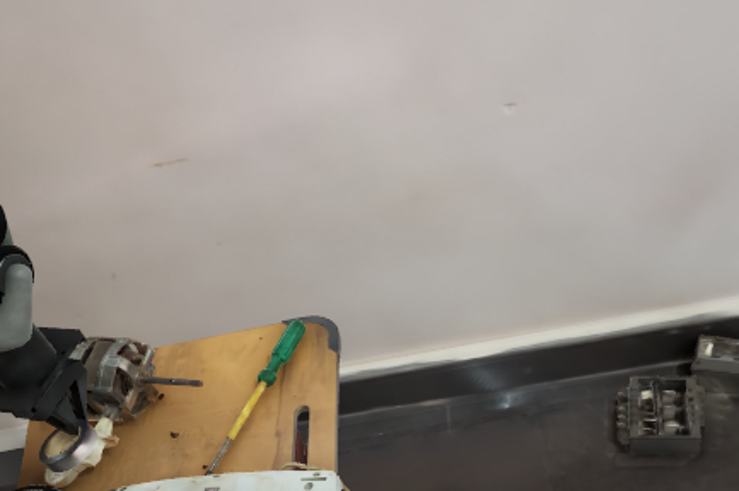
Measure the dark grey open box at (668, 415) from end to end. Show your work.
True span ≈ 14.7 cm
Endpoints: (617, 415), (704, 415)
Span in pixels = 704 − 617 = 87 px
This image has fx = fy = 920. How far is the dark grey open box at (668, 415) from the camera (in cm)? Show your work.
Distance = focal length × true span ÷ span in pixels = 920 × 14.7 ÷ 87 = 155.4 cm
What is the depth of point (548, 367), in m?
1.704
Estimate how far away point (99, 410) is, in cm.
110.5
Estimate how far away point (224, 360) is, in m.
1.179
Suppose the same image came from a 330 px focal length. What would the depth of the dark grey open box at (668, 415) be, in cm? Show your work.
Distance = focal length × true span ÷ span in pixels = 330 × 14.7 ÷ 87 = 55.8 cm
